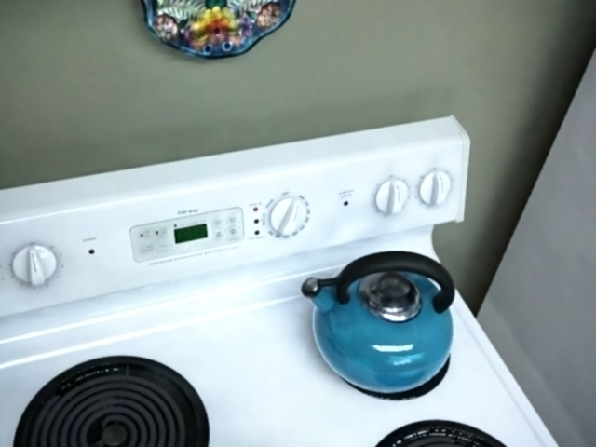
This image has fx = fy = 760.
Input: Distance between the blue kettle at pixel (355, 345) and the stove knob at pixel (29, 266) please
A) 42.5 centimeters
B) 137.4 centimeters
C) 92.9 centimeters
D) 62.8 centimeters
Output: A)
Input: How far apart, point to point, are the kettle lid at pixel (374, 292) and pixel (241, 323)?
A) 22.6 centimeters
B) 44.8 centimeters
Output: A)
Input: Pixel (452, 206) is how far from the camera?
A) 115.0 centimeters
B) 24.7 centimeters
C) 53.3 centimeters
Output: A)
